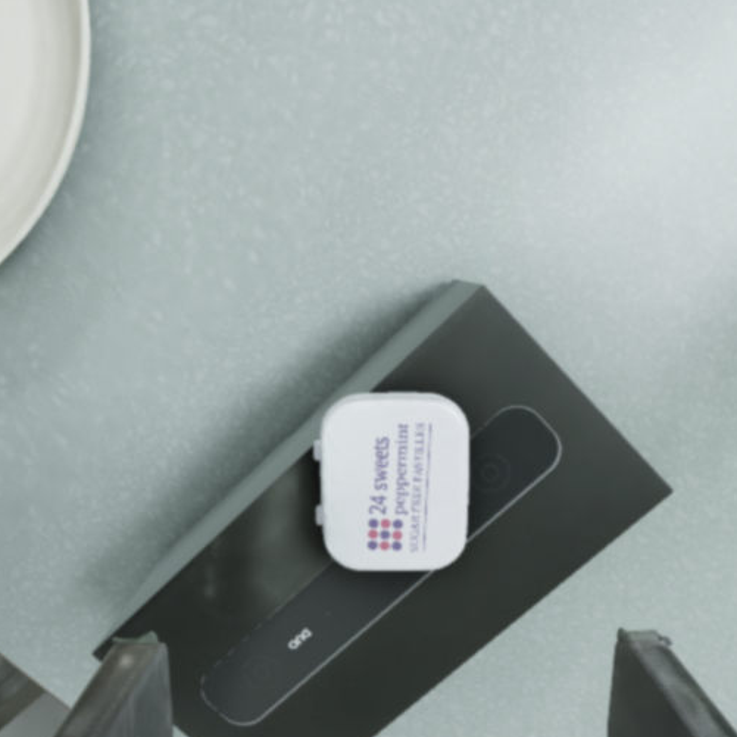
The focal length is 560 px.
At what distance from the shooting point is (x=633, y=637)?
91 mm

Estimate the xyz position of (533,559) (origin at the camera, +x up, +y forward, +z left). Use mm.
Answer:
(-69, 203, -60)

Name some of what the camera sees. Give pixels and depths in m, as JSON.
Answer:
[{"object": "small white container", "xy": [405, 437], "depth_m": 0.180}]

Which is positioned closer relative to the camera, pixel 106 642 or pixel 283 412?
pixel 106 642

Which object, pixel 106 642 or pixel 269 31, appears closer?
pixel 106 642

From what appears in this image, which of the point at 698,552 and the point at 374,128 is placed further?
the point at 698,552

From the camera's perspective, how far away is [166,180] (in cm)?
25.4

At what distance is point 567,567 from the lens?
8.00 inches

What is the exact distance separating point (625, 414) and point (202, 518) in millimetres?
215

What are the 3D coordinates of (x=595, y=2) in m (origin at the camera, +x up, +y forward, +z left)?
(0.154, 0.237, -0.095)

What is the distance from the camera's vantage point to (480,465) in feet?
0.645

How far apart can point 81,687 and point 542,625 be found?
0.817 feet

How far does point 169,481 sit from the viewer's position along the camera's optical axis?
0.280 meters

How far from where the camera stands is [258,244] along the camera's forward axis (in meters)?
0.258

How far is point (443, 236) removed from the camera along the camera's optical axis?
256 mm

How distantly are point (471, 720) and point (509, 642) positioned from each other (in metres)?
0.051

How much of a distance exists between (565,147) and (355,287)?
0.365ft

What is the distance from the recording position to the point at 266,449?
27.6 centimetres
